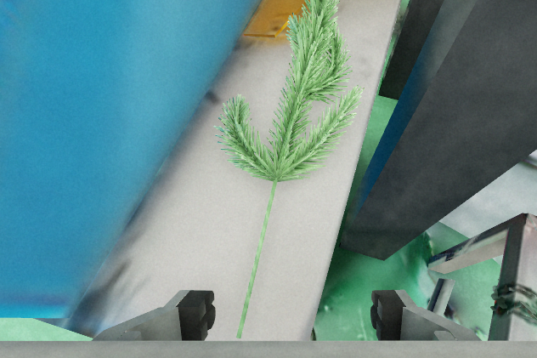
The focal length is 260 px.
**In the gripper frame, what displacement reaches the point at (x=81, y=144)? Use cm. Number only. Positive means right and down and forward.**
(-10.1, -7.4, 1.4)

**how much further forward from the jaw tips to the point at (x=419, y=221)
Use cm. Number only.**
37.5

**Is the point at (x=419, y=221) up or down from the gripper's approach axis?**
down

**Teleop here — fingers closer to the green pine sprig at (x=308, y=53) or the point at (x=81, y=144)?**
point at (x=81, y=144)

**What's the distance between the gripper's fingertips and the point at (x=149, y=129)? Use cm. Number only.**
13.6

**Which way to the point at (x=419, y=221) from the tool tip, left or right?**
right

